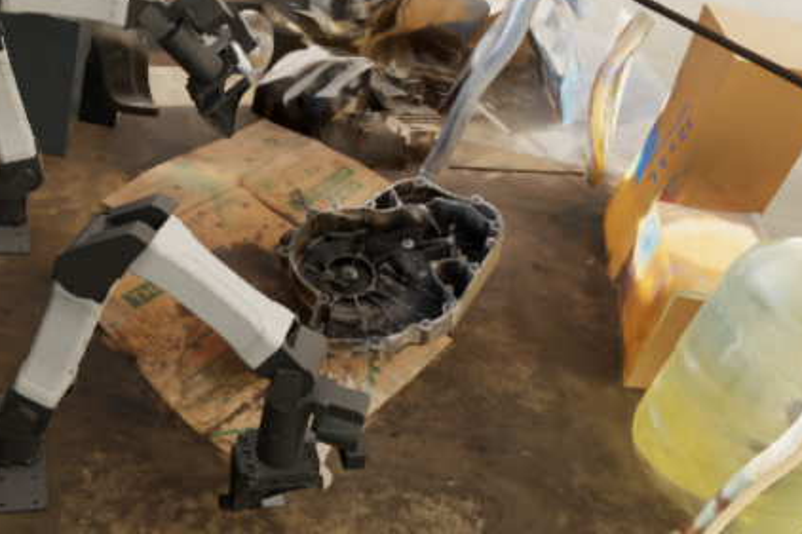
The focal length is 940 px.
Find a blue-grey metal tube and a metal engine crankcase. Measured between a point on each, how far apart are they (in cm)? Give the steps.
Blue-grey metal tube: at (512, 33), depth ≈ 191.5 cm
Metal engine crankcase: at (363, 305), depth ≈ 163.7 cm
Difference across the image ≈ 61.7 cm
Depth difference = 191.5 - 163.7 = 27.8 cm
Distance = sqrt(difference across the image^2 + depth difference^2) = sqrt(61.7^2 + 27.8^2) = 67.7 cm
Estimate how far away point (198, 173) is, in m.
1.848
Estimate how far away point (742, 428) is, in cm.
140.5
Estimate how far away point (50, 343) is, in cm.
110.3
